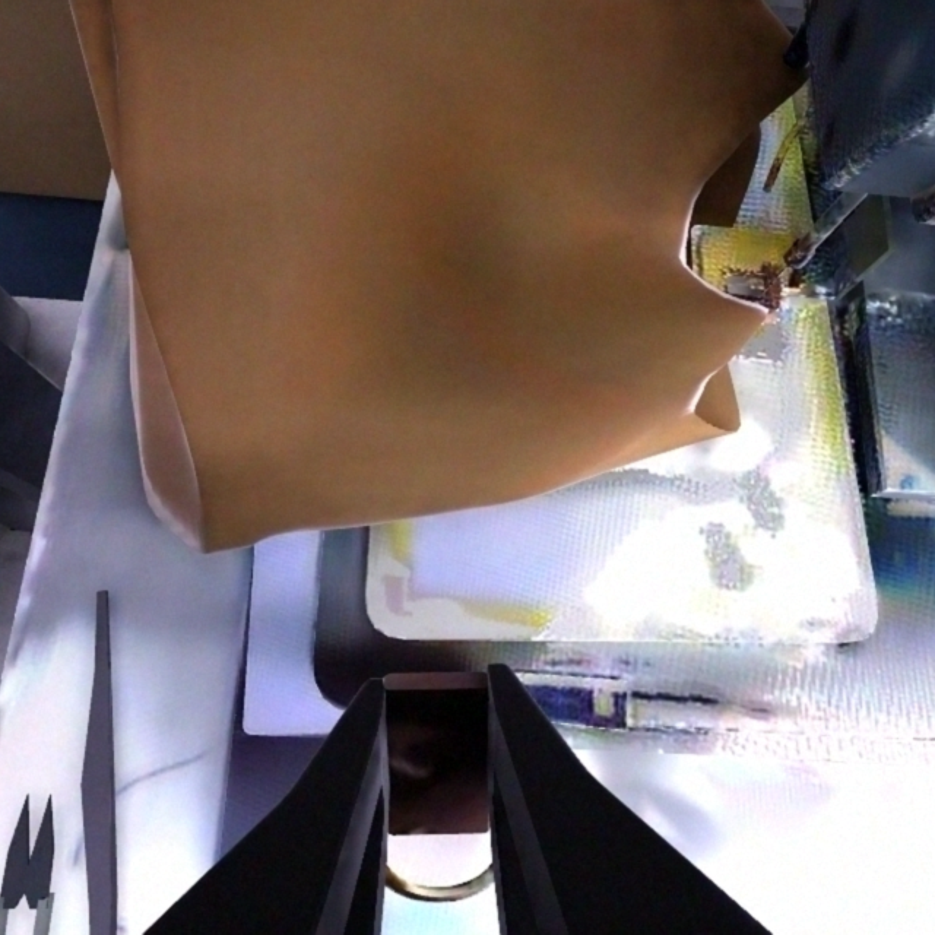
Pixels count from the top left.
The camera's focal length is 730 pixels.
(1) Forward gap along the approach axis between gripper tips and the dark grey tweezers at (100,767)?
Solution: 124 mm more.
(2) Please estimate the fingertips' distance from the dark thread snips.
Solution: It's 251 mm.
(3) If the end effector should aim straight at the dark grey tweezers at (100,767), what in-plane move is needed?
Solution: That's 132 mm to the left and 148 mm down.
